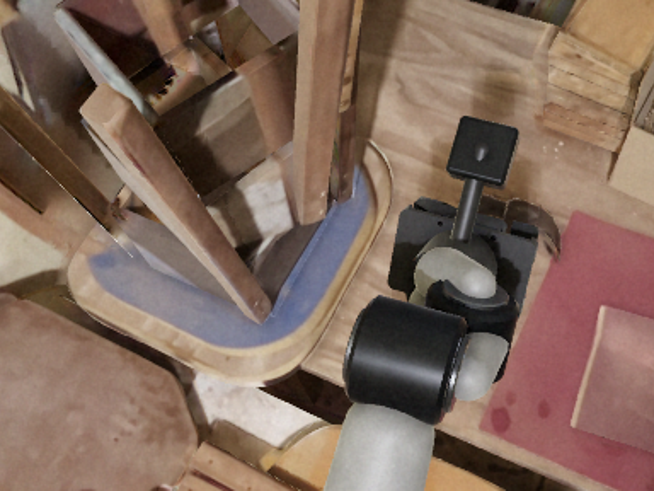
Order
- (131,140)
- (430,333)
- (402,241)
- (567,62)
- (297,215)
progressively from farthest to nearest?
1. (567,62)
2. (297,215)
3. (402,241)
4. (131,140)
5. (430,333)

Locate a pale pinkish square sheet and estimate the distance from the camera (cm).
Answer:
[617,387], 90.7 cm

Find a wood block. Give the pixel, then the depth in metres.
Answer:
(567, 125), 1.034 metres

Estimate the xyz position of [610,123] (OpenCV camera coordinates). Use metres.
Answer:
(0.314, -0.135, 0.992)

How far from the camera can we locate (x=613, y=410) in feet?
2.944

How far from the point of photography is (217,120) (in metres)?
0.716

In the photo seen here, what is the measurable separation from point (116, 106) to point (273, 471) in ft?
1.606

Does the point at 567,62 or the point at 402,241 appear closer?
the point at 402,241

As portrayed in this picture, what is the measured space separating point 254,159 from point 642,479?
48.2cm

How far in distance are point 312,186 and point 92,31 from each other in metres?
0.231

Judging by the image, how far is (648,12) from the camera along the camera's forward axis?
3.089 ft

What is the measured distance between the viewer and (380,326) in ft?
1.636

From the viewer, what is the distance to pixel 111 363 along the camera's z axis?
3.180 feet

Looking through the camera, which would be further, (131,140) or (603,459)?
(603,459)

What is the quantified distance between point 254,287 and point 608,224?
0.402m

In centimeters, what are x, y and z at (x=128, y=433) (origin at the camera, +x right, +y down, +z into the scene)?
(-20.2, 19.2, 93.5)

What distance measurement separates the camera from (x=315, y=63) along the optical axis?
1.874 feet

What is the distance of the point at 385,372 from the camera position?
0.492m

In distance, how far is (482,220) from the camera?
0.658m
